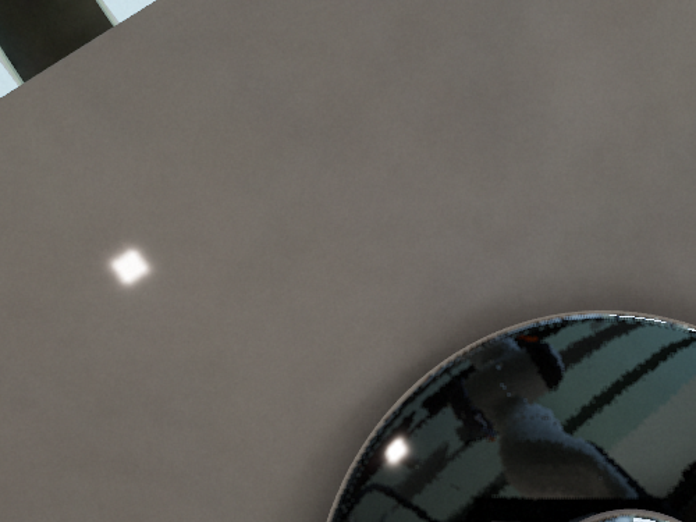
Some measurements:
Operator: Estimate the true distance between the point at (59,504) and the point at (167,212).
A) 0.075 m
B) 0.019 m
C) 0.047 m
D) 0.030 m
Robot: A
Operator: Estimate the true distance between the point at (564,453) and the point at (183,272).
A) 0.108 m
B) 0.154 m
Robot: A
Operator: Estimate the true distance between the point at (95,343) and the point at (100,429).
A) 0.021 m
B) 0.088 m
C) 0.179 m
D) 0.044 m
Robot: A
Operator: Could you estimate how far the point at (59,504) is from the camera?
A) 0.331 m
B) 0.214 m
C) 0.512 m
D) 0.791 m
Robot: B
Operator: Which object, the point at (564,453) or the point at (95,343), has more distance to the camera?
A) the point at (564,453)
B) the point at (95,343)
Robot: B
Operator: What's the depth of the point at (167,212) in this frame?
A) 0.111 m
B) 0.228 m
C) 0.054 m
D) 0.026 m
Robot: B
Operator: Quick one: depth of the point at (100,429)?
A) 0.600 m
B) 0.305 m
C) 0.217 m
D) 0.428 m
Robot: C
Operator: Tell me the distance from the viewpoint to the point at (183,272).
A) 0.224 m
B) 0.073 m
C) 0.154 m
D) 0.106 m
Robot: A
